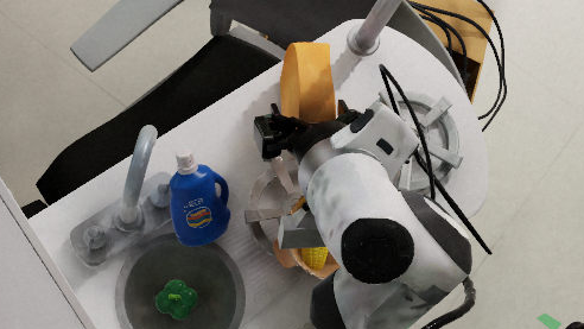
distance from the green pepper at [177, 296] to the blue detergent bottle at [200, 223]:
0.1 metres
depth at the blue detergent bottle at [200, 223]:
1.3 metres
